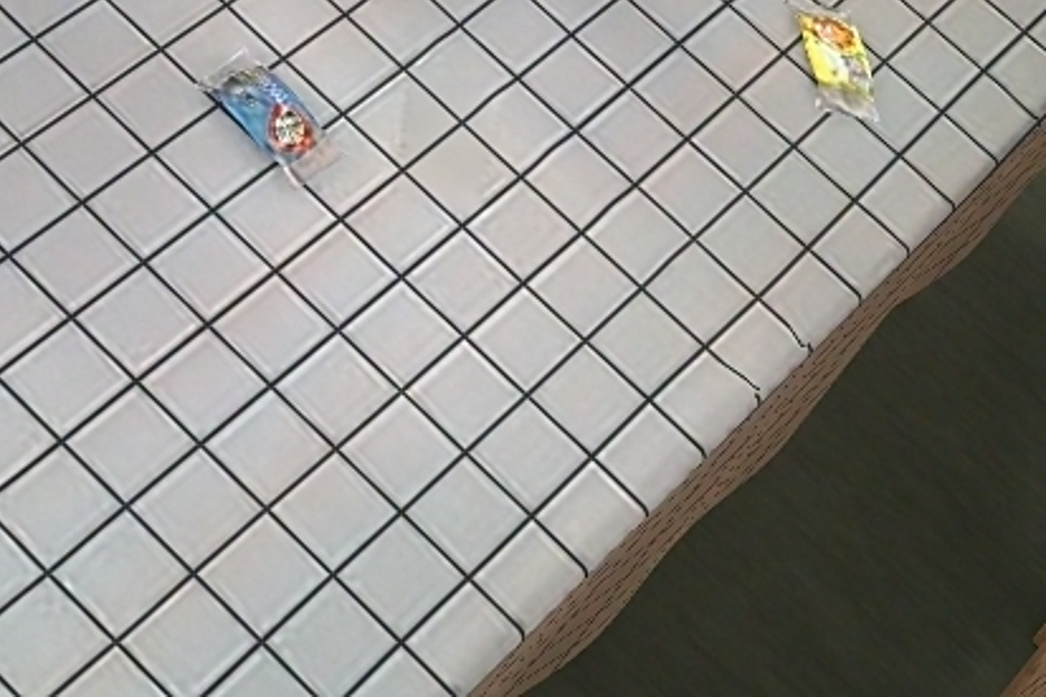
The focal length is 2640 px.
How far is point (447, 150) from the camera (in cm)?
123.2
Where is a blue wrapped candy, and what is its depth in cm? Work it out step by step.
Position in the image: (262, 115)
Opposite edges: (221, 66), (324, 171)
Size in pixels = √((324 − 221)² + (171 − 66)²) = 147 px
Real size ≈ 6.9 cm
Depth = focal length × real size / size in pixels = 2640 × 6.9 / 147 = 123.9 cm
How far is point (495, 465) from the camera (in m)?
1.137
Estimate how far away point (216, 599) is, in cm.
105.4
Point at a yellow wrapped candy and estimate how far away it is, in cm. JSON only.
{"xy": [821, 29], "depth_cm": 135.6}
